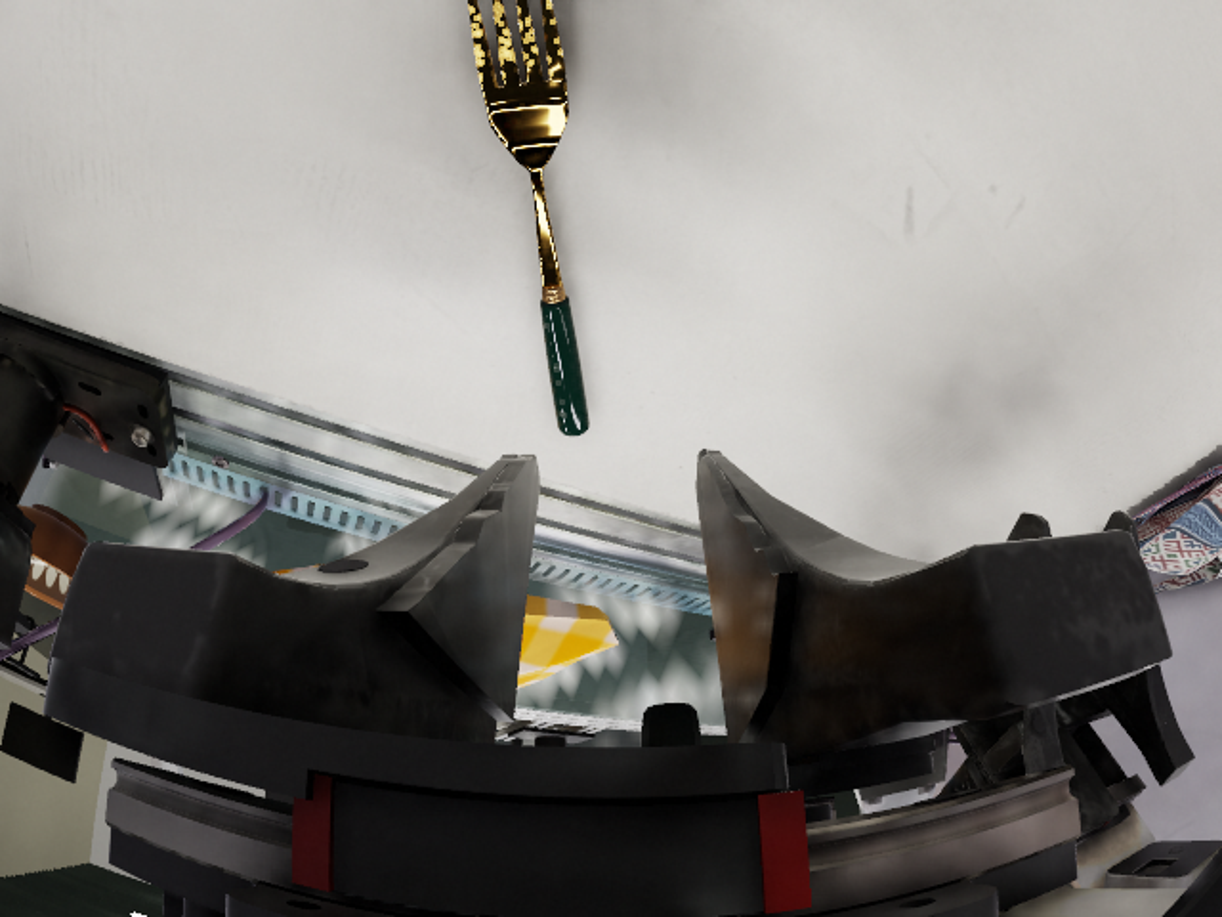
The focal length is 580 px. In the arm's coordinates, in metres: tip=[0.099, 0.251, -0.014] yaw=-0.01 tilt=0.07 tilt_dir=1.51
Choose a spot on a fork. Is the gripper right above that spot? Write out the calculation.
Fork: pixel (541, 104)
Where the gripper would land: (610, 262)
Offset right in the picture ≈ -0.020 m
Offset up in the picture ≈ 0.060 m
Picture right, in the arm's axes = (cos(yaw), sin(yaw)) = (cos(-0.01), sin(-0.01)) = (1.000, -0.010)
Picture up, in the arm's axes = (-sin(yaw), cos(yaw)) = (0.010, 1.000)
Move = offset right × picture right + offset up × picture up = -0.020 × (1.000, -0.010) + 0.060 × (0.010, 1.000) = (-0.019, 0.060) m
Target = tip + move = (0.099, 0.251) + (-0.019, 0.060) = (0.080, 0.311) m
Distance to move = √((-0.019)² + 0.060²) = 0.063 m
Lined up (within 0.02 m)? 0.063 ≥ 0.02, so no
